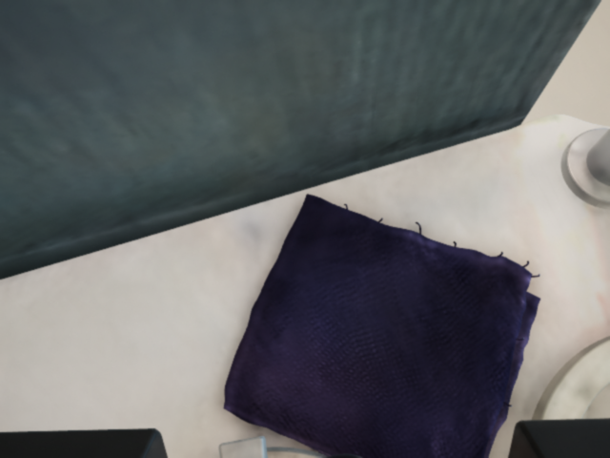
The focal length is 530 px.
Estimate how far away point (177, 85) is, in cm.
17.4
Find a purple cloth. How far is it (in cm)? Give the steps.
Pixel: (430, 349)
Edges: (257, 299), (513, 388)
Apparent size = √((513 − 257)² + (388 − 299)²) = 271 px
Real size ≈ 11.4 cm
Distance from the camera = focal length × real size ÷ apparent size = 530 × 11.4 ÷ 271 = 22.3 cm
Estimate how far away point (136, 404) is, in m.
0.229
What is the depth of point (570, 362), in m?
0.222
